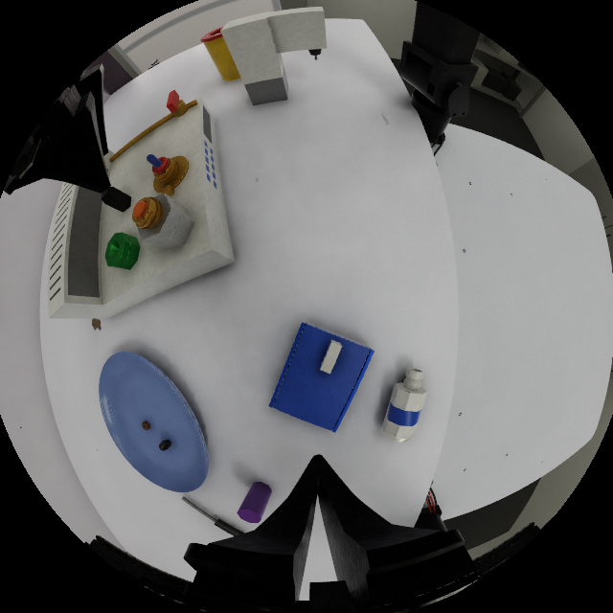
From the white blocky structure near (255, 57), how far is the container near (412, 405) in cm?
about 37.9 centimeters
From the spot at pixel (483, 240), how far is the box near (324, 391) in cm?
about 27.4 centimeters
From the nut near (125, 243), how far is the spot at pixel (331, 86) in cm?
about 31.7 centimeters
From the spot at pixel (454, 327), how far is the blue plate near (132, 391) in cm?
about 37.2 centimeters
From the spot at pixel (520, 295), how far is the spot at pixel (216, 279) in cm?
about 38.9 centimeters
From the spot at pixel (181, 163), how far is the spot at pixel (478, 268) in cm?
about 35.6 centimeters
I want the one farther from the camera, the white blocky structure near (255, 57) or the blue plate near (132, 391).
the blue plate
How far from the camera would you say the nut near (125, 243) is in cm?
about 14.6 centimeters
